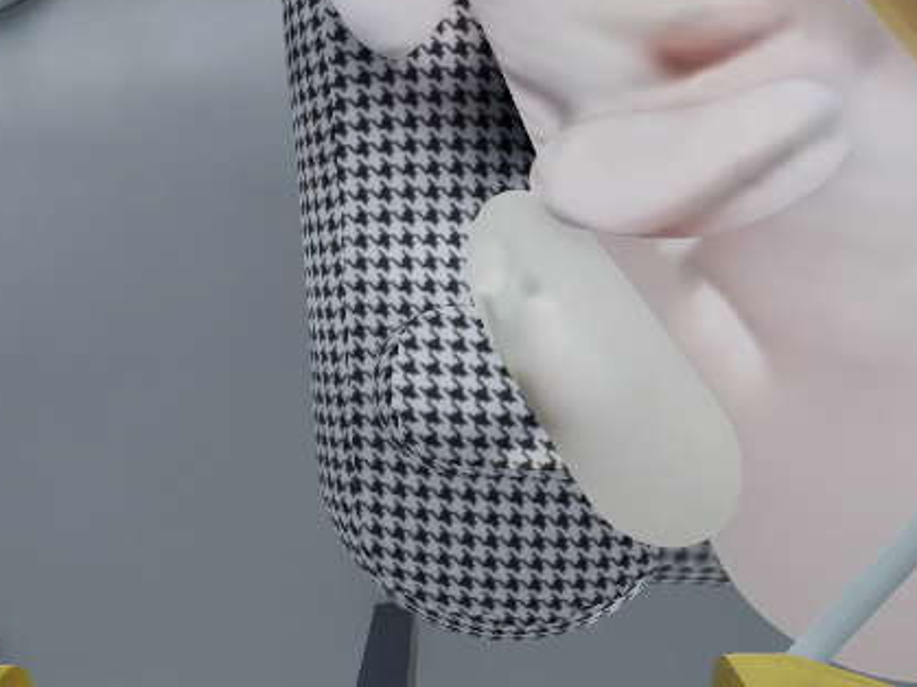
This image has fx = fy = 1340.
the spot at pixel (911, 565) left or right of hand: Right
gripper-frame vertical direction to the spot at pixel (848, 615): Down
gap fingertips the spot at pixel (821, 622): 19 cm
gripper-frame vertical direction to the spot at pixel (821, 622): Down
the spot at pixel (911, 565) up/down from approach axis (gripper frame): 10 cm down
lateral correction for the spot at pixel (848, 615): 9 cm right
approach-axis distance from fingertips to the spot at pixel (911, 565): 14 cm
